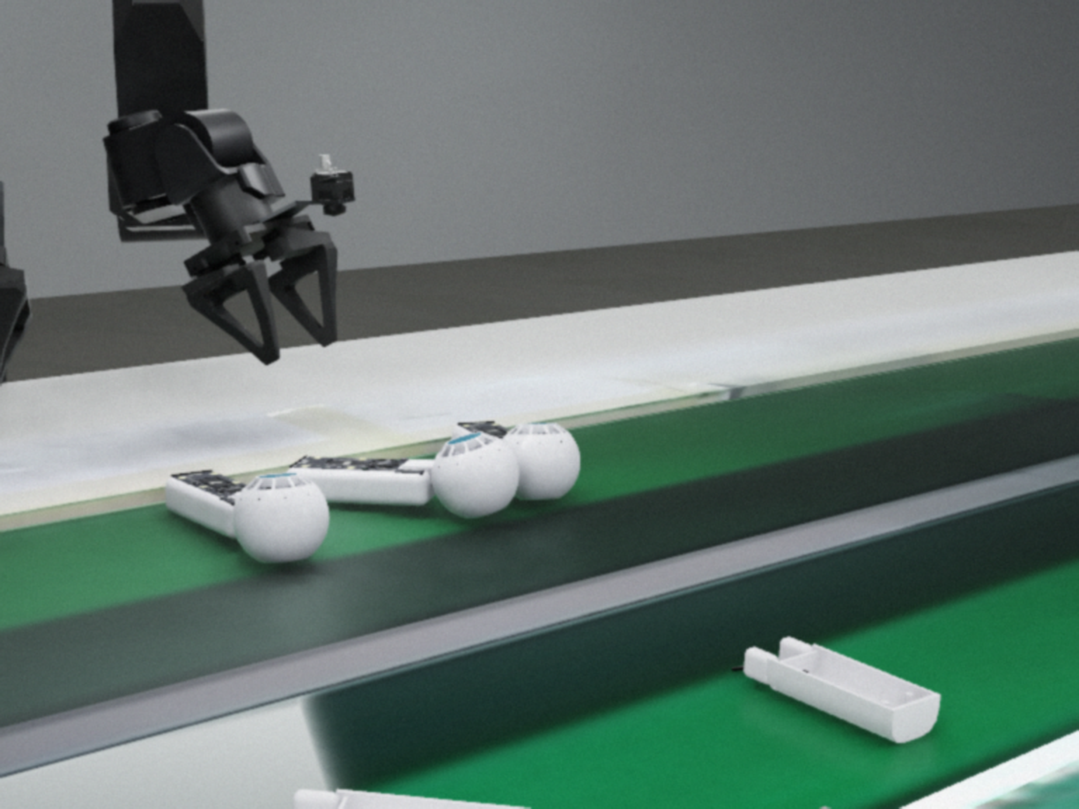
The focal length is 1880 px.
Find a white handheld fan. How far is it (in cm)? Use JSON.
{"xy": [472, 492], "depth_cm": 138.1}
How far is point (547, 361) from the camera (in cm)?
191.6
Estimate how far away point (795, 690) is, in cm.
109.1
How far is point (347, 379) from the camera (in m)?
1.789
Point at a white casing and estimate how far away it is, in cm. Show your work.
Pixel: (859, 691)
Edge pixels: (747, 649), (933, 724)
Apparent span = sqrt((933 - 747)^2 + (724 - 649)^2) = 201 px
Actual span: about 11.8 cm
Depth = focal length * actual span / apparent span = 1880 * 11.8 / 201 = 110.4 cm
